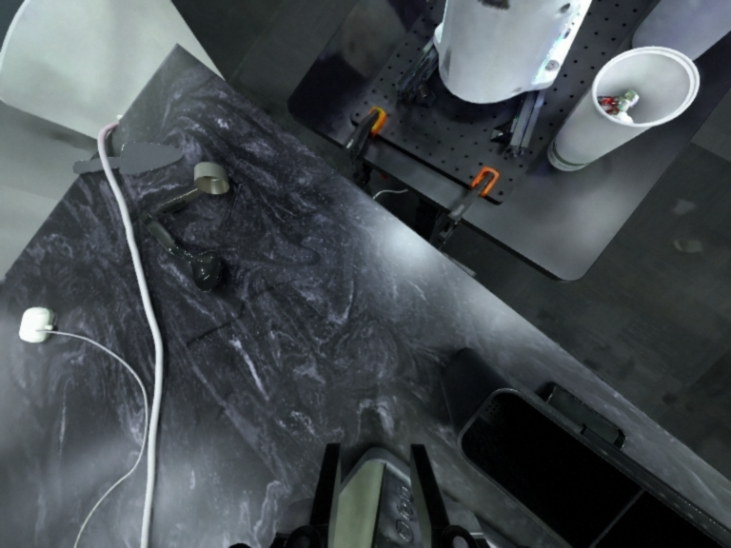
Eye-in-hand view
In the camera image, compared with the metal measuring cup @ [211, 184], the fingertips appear lower.
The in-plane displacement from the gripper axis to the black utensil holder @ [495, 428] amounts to 135 millimeters to the right and 74 millimeters down.
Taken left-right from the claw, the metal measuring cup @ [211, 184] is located 244 millimeters to the left.
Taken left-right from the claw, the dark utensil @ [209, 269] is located 242 millimeters to the left.
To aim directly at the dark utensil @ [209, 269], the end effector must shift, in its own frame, up.
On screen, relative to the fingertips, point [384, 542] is lower.
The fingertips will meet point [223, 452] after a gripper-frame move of 202 millimeters to the left, 158 millimeters down and 180 millimeters forward.
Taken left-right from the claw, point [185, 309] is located 283 millimeters to the left.
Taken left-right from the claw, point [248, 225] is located 180 millimeters to the left.
